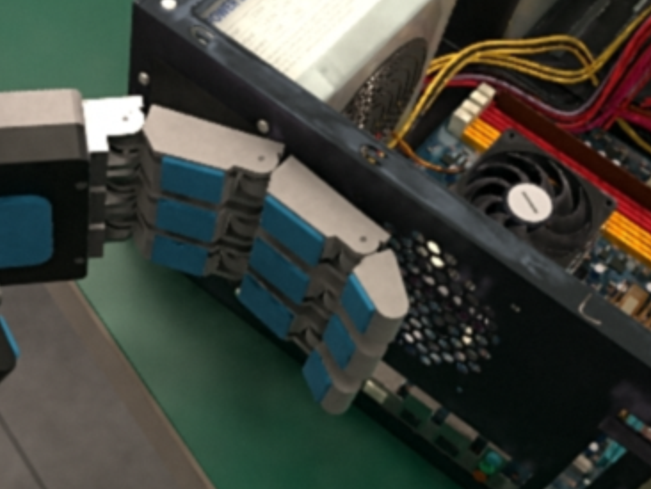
the spot at pixel 580,114 distance from viewpoint: 70.4 centimetres
depth of the spot at pixel 166,169: 49.3 centimetres
the spot at pixel 166,281-the spot at pixel 331,367 closer to camera: the spot at pixel 331,367
the spot at pixel 504,436 depth estimate: 54.5 centimetres
3D dist the spot at pixel 73,141 to the spot at pixel 290,230: 9.8 centimetres
the spot at pixel 290,230 depth value: 48.9 centimetres
camera range to the spot at pixel 73,141: 47.5 centimetres
straight-line distance the spot at pixel 580,114 to the spot at pixel 331,367: 26.8 centimetres
